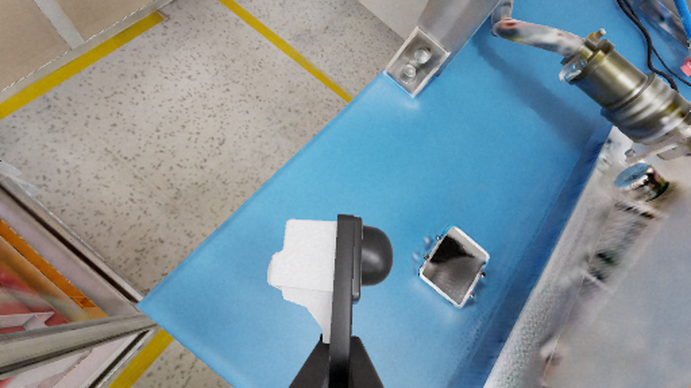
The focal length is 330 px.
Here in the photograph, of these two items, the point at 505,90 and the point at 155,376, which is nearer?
the point at 505,90

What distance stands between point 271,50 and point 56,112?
76.8cm

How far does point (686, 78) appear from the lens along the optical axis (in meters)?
0.405

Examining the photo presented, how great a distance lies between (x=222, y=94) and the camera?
1221 mm

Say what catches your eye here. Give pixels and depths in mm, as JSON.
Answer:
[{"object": "round cable connector", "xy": [625, 105], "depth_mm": 254}, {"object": "small square metal container", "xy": [454, 274], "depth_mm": 289}]

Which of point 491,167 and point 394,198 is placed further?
point 491,167

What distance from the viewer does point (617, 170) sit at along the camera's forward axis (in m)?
0.296

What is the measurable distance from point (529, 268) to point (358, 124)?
0.588ft

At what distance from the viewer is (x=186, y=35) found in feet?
4.126

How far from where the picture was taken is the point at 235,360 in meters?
0.201

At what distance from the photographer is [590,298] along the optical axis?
234 mm

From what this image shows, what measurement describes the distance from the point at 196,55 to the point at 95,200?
628 millimetres

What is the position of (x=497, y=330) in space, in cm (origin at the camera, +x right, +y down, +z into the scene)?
(11.0, 9.9, 23.7)

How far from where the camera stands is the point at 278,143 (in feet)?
4.000

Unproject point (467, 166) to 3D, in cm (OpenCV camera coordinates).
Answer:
(10.7, -2.4, 28.6)

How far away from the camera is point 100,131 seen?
108.0 centimetres

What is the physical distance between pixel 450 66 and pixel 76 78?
1320mm

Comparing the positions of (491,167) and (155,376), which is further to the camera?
(155,376)
